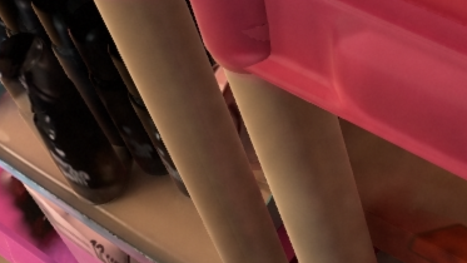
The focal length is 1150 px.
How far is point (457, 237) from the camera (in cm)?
45.4
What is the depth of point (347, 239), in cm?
44.7
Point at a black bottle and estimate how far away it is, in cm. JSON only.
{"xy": [75, 158], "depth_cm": 64.5}
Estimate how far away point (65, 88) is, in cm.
61.3
